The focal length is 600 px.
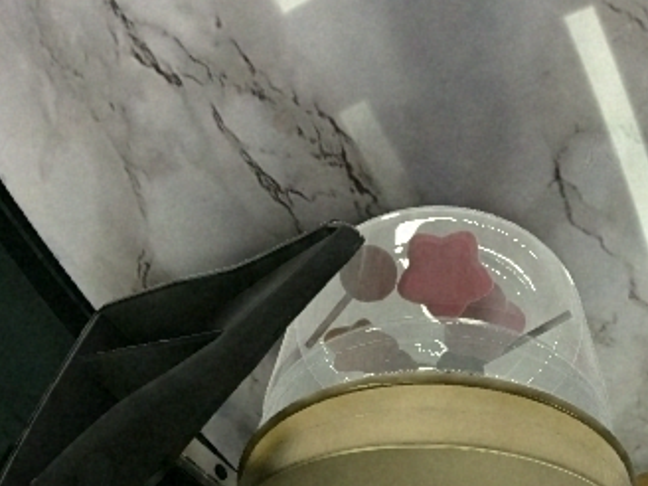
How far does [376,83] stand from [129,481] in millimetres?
103

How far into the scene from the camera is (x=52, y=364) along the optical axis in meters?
0.203

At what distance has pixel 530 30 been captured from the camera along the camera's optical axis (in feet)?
0.408

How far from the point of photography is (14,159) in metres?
0.167

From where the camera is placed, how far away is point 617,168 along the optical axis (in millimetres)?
135

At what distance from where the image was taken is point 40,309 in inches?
7.49

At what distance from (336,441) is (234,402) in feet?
0.392

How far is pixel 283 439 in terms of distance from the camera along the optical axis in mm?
97

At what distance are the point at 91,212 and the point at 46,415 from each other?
6.6 cm

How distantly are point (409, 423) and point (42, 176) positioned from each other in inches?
5.41

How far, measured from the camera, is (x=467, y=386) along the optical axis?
9.0cm

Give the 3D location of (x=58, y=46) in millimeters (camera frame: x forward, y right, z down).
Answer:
(147, -73, -54)

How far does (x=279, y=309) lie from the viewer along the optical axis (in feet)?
0.422

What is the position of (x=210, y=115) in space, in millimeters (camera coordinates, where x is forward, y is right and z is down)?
(150, -30, -33)

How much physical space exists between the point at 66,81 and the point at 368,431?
0.126 meters

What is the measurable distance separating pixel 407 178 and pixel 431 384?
0.226 ft

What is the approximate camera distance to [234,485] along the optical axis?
0.176 meters

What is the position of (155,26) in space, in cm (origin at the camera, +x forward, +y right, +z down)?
(14.0, -4.4, -5.4)
